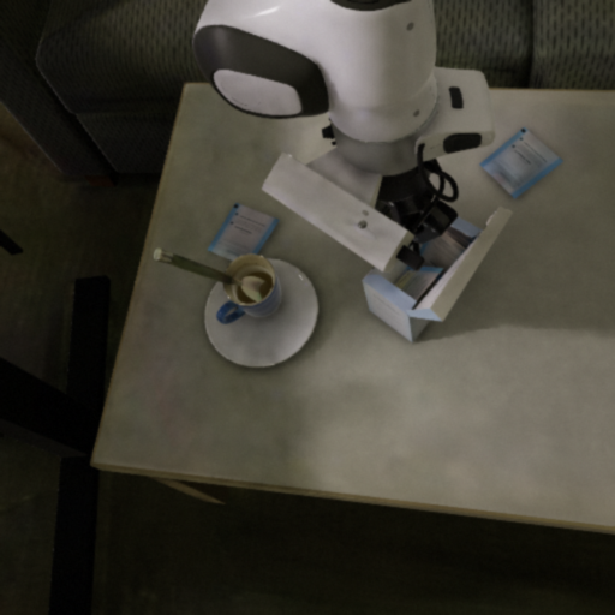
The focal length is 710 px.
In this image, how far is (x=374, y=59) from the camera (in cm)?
47.0

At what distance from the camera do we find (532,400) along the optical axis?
31.33 inches

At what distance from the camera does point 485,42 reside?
3.346 ft

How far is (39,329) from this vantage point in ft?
4.783

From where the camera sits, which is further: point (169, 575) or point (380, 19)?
point (169, 575)

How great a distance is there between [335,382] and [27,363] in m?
0.843

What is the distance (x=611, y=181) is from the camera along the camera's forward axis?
880mm

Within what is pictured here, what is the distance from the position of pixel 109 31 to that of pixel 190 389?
615 mm

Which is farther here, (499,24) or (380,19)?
(499,24)

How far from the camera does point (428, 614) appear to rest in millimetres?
1151

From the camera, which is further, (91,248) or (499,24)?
(91,248)

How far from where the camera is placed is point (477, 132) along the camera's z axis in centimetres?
56.5

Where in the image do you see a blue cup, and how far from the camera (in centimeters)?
(245,262), 83.9 centimeters

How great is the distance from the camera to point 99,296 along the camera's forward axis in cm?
137.7

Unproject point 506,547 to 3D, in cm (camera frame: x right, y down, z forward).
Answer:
(32.6, 39.3, 117.0)

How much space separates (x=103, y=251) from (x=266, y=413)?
2.641ft

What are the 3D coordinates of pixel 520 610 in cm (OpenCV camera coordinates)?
(33.9, 48.2, 113.3)

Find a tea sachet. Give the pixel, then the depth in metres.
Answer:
[518, 163], 0.904 metres

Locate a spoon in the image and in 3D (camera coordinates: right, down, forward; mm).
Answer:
(252,288), at (-65, -22, 853)

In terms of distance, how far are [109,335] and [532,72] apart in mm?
913
